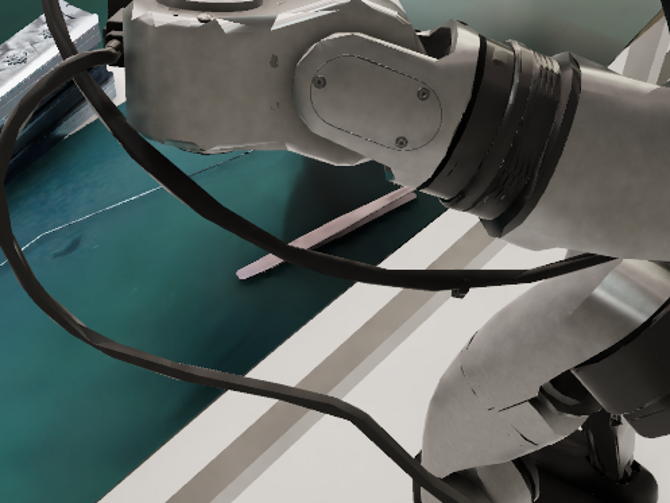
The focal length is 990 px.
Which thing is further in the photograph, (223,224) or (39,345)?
(39,345)

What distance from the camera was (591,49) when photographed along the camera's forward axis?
674mm

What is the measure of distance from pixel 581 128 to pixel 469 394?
17.91 inches

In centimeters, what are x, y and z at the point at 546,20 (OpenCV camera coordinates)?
(14.6, -15.9, 69.5)

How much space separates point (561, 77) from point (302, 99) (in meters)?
0.088

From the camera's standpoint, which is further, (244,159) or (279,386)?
(244,159)

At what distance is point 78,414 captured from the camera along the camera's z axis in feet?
1.562

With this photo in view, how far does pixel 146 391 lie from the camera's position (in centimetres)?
48.6

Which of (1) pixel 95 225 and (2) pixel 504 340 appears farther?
(2) pixel 504 340

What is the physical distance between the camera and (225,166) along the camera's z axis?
59.4 cm

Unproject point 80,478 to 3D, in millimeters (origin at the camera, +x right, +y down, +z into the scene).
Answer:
(-118, 104, 453)

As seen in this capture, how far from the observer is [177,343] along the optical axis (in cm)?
50.6

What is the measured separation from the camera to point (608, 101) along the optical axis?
1.090 feet

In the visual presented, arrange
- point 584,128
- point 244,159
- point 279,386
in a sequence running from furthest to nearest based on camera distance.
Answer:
point 244,159
point 279,386
point 584,128

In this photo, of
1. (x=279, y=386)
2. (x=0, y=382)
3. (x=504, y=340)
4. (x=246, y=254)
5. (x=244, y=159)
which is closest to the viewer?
(x=279, y=386)

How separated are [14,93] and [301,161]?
0.551 ft

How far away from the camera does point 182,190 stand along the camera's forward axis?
0.361 m

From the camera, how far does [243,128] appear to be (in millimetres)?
325

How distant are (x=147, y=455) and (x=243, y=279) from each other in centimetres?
11.3

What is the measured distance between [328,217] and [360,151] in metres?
0.235

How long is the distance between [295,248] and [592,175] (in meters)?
0.110

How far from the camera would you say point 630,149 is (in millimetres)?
332

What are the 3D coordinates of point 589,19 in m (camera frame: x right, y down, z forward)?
(0.176, -0.160, 0.696)
